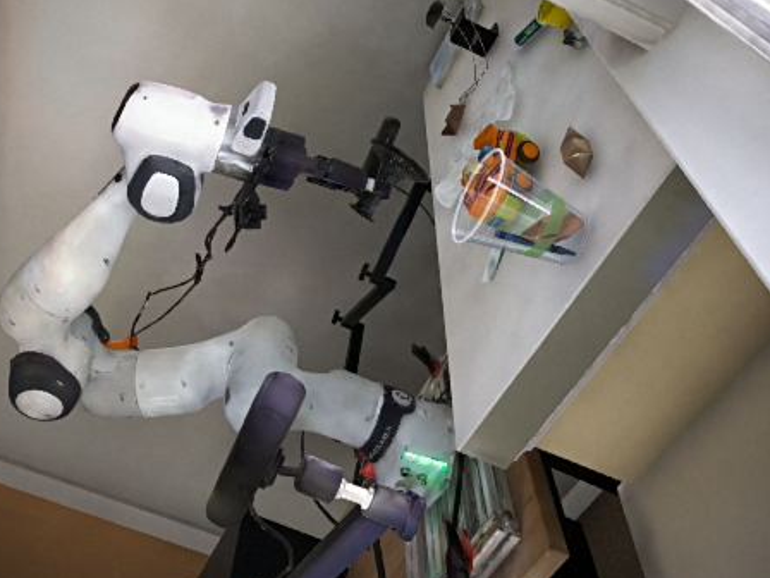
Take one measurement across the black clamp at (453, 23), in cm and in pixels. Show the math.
Physical size ≈ 12.7 cm
Opposite edges: (428, 11), (494, 42)
Size in the image = √((494 - 428)² + (42 - 11)²) = 73 px
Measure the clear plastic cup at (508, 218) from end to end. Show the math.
Physical size ≈ 12.6 cm
Opposite edges: (466, 186), (566, 263)
Size in the image = √((566 - 466)² + (263 - 186)²) = 126 px
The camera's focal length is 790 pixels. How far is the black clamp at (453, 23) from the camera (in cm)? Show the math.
Depth = focal length · physical size / size in the image = 790 · 12.7 / 73 = 137.4 cm
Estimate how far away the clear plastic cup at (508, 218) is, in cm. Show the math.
Depth = focal length · physical size / size in the image = 790 · 12.6 / 126 = 79.0 cm
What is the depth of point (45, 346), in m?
1.178
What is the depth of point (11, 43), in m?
1.830
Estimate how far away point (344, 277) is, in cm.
210.1
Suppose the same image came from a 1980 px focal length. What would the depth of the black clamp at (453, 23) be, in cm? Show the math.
Depth = focal length · physical size / size in the image = 1980 · 12.7 / 73 = 344.5 cm
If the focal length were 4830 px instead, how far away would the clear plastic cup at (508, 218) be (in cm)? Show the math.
Depth = focal length · physical size / size in the image = 4830 · 12.6 / 126 = 483.0 cm
